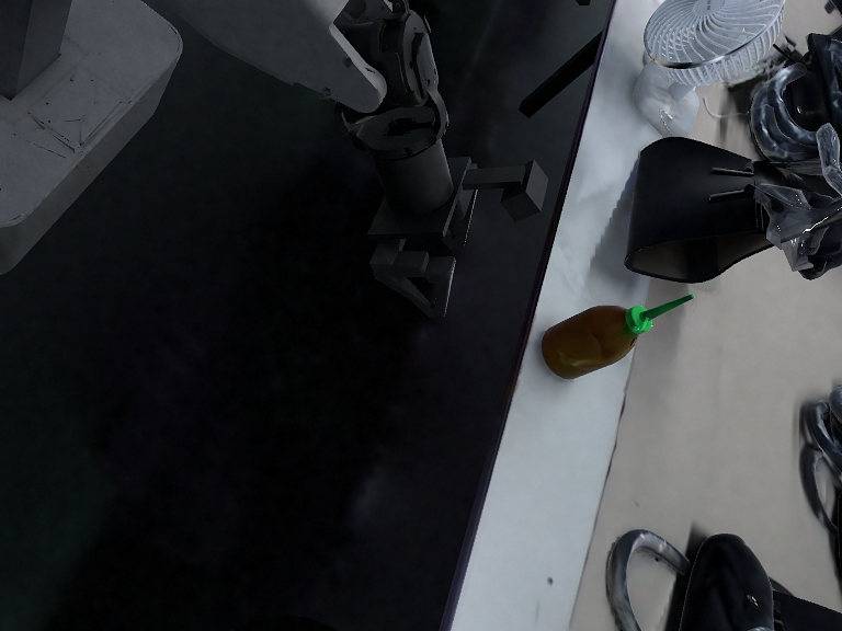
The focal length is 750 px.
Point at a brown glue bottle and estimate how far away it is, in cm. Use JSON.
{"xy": [567, 341], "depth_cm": 76.7}
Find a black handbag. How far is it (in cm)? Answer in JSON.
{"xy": [683, 238], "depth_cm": 81.6}
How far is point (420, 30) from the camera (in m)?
0.542
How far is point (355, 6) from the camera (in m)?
0.568
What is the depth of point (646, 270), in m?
0.867
